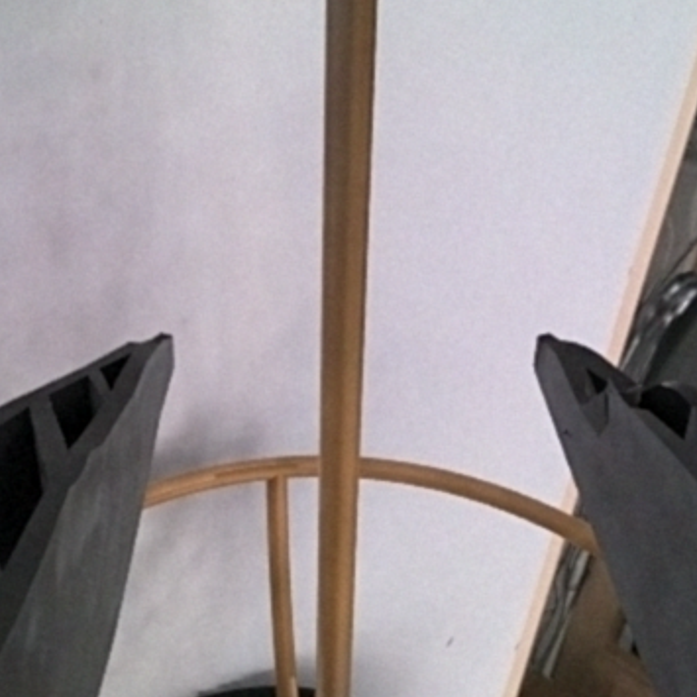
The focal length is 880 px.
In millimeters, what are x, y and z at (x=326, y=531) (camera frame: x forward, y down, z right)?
(119, 24, -3)

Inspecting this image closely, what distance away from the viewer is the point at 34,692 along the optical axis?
61 millimetres

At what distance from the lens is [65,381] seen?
0.088 m

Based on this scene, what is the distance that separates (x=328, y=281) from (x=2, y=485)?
4.2cm

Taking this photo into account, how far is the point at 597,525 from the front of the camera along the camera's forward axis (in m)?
0.094

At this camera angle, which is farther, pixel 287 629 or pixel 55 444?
pixel 287 629

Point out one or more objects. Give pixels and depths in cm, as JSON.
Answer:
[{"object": "gold wire hat stand", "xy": [336, 595], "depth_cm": 12.5}]

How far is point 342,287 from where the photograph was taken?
101 mm

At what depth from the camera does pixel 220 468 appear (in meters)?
0.212

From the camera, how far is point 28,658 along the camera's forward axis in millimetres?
60

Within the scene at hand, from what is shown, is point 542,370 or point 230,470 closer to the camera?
point 542,370

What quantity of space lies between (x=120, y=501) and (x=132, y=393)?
0.43 inches

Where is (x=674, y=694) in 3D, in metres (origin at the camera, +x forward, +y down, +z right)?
(0.079, 0.029, 0.028)

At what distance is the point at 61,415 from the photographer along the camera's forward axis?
0.286ft

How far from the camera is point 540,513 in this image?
0.204 metres

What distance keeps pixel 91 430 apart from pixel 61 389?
0.034 ft

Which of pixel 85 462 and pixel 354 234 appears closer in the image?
pixel 85 462
